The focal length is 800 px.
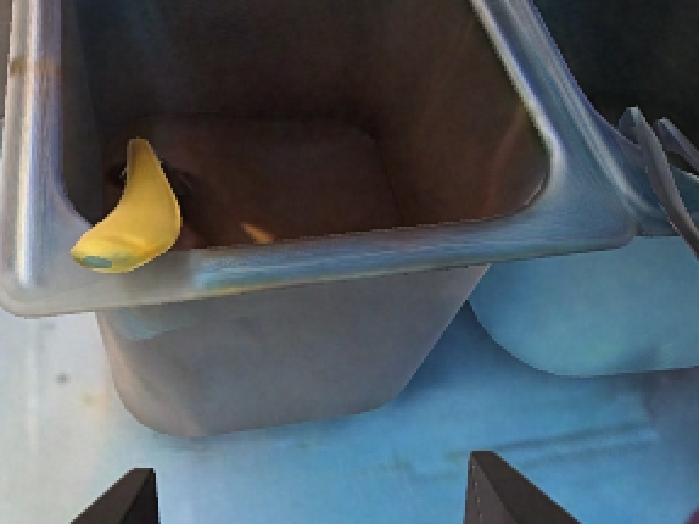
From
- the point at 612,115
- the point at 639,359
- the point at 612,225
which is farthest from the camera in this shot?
the point at 612,115

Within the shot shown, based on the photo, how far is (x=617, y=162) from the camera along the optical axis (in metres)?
0.232

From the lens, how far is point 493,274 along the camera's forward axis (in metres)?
0.332

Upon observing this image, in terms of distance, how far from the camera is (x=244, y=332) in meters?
0.231

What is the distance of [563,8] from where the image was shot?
354 millimetres

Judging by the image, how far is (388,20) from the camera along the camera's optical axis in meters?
0.320

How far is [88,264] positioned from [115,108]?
196 millimetres

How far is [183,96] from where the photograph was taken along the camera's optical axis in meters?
0.341

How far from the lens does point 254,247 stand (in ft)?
0.623

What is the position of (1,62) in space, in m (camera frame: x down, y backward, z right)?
(-0.092, -0.350, -0.160)

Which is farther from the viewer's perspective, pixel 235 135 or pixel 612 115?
pixel 612 115

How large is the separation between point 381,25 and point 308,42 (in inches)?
1.29

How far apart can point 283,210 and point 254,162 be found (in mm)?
29

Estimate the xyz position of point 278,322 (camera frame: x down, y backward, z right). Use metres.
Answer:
(0.016, -0.231, -0.021)

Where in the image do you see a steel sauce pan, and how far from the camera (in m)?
[368,184], 0.345 m

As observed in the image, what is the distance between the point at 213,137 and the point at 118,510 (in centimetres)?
27.2

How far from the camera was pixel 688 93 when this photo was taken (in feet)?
1.300
